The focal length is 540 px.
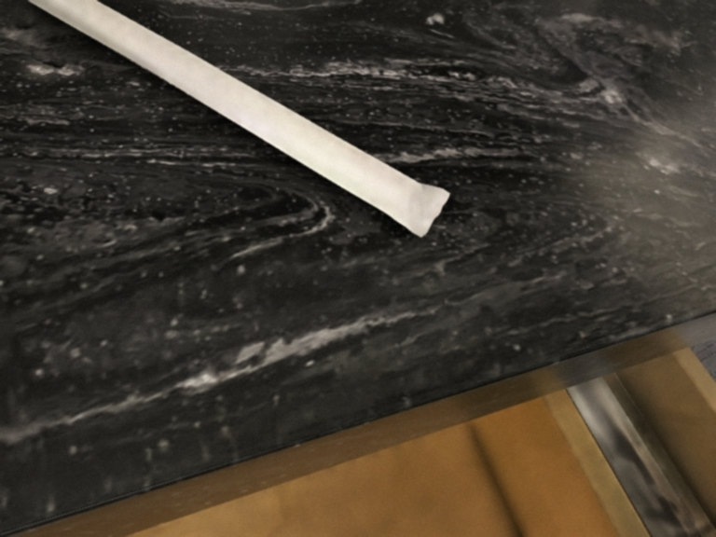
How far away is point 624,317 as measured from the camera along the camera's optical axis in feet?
0.585

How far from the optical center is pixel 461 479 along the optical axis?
0.958ft

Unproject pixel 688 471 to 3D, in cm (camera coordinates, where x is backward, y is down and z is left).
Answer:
(-26.7, 10.0, -16.2)

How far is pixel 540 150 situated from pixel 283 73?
0.110 metres

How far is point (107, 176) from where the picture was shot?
0.181 meters

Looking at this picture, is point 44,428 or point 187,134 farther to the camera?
point 187,134

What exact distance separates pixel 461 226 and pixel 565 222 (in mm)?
40

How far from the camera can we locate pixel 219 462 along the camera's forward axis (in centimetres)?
13.5

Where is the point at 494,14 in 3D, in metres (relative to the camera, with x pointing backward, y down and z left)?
(-0.277, -0.129, -0.069)

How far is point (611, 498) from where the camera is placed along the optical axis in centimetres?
21.6

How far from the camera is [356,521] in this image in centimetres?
27.3

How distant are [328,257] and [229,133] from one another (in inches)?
2.56

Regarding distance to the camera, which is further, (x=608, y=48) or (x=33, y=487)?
(x=608, y=48)

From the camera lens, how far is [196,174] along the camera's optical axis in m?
0.187

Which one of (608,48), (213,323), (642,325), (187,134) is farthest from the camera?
(608,48)

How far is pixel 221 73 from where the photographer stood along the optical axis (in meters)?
0.200

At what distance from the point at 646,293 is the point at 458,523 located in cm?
16.1
